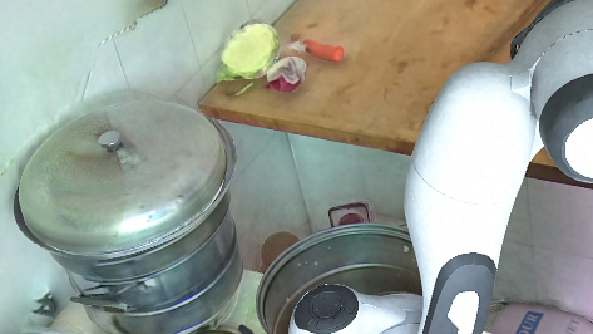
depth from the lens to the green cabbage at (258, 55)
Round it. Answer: Approximately 2.2 m.
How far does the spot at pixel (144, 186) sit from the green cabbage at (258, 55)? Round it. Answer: Approximately 0.6 m.
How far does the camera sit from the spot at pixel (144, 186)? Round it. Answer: Approximately 1.6 m.
